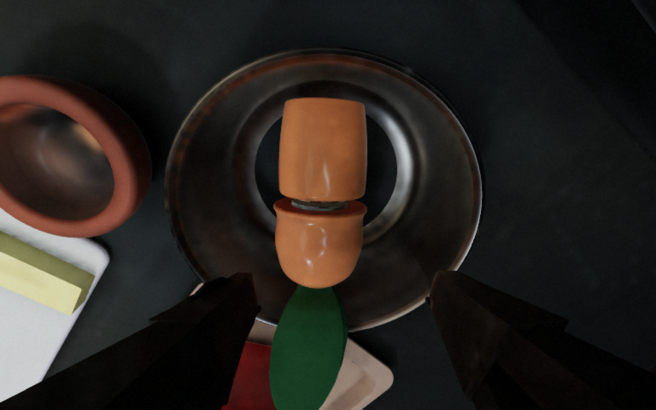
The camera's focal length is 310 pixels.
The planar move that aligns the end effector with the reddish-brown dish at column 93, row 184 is 11.7 cm to the left and 2.0 cm up.
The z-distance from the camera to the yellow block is 16.5 cm.
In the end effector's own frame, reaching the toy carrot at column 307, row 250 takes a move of 1.2 cm to the left, 0.2 cm up and 2.5 cm forward.
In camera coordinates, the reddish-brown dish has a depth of 14.9 cm.
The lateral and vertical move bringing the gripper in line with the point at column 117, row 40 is 9.5 cm to the left and 8.2 cm up.
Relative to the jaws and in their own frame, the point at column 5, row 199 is 14.1 cm to the left, 1.7 cm up and 4.3 cm forward.
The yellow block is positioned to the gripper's left.
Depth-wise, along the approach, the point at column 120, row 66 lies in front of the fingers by 6.5 cm.
